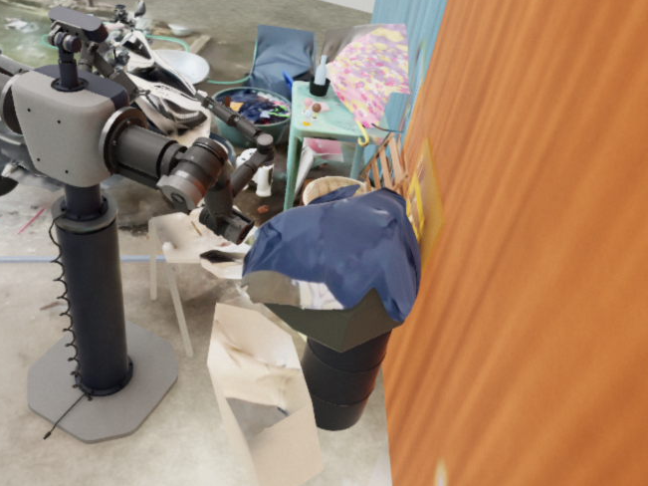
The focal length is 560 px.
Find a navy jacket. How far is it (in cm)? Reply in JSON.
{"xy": [315, 264], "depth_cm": 164.8}
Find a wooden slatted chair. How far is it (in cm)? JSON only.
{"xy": [397, 162], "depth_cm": 239.1}
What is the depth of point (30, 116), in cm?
140.7
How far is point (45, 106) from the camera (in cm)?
136.1
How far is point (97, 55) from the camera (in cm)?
207.6
